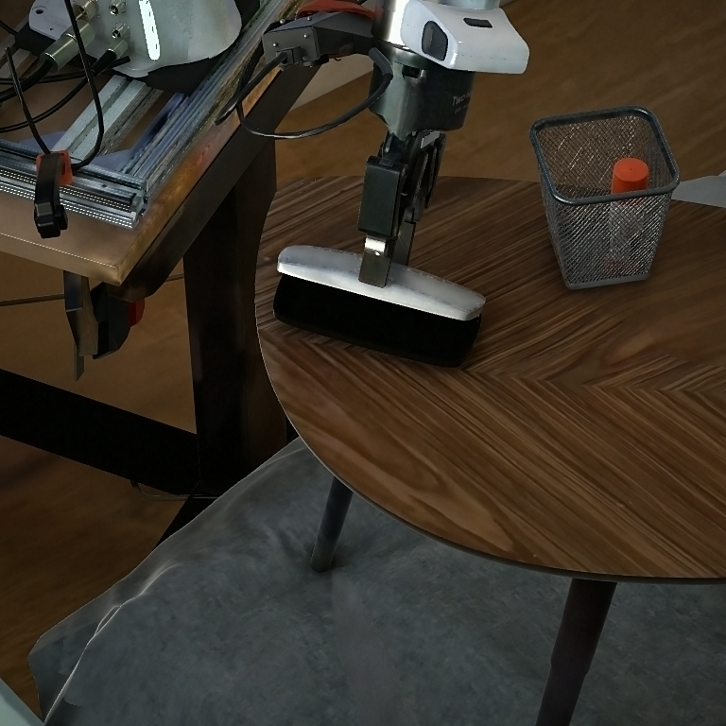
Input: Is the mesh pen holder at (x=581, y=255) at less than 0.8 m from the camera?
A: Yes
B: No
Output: B: No
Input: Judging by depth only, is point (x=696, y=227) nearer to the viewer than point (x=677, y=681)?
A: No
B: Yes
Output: B: Yes
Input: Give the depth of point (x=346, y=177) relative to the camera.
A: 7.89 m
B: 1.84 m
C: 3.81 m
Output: B: 1.84 m
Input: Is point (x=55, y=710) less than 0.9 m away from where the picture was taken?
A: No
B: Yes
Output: A: No
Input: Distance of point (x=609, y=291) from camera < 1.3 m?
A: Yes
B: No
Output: B: No
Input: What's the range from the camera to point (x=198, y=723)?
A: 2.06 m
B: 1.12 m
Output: A: 2.06 m
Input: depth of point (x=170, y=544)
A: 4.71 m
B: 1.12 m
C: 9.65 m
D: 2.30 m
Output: D: 2.30 m
